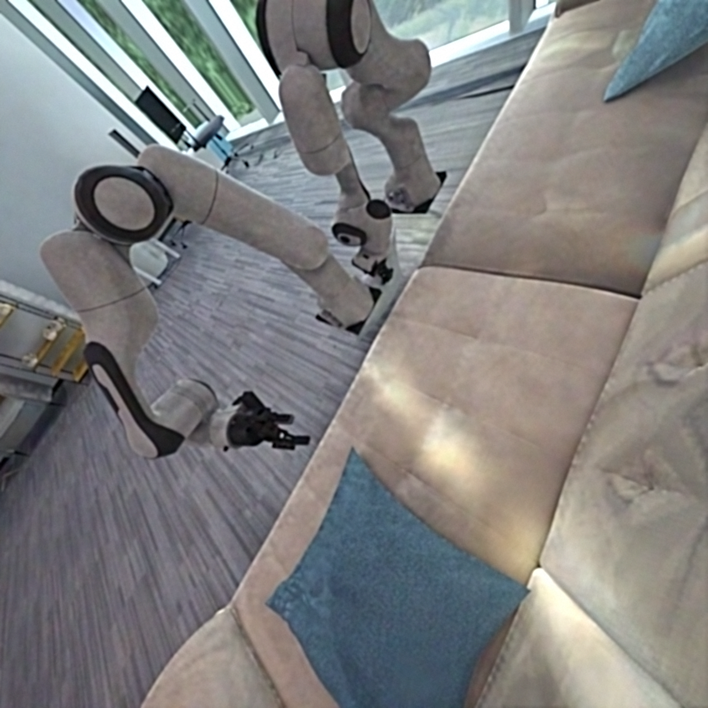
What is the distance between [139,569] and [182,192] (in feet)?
6.87

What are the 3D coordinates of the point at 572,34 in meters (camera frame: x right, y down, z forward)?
(0.787, -1.150, 1.000)

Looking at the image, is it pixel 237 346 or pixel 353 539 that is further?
pixel 237 346

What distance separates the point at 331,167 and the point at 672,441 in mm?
758

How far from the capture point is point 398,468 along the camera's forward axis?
27.96 inches

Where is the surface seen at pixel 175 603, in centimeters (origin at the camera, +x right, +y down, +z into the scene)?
(-88.5, 123.4, 137.3)

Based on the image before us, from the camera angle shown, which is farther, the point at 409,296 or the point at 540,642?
the point at 409,296

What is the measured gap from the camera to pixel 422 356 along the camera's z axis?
789mm

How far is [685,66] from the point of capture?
29.76 inches

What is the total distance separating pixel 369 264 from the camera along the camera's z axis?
2.871 feet

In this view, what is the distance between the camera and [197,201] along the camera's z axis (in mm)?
500

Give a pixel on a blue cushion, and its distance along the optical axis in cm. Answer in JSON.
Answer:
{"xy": [407, 587], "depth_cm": 49.2}

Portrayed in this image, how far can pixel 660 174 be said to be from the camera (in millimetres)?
688

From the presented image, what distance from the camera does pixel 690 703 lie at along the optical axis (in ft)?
0.86

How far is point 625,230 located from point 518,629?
0.88 meters

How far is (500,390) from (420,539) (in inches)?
14.44

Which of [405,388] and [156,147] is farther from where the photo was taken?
[405,388]

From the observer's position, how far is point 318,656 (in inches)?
21.82
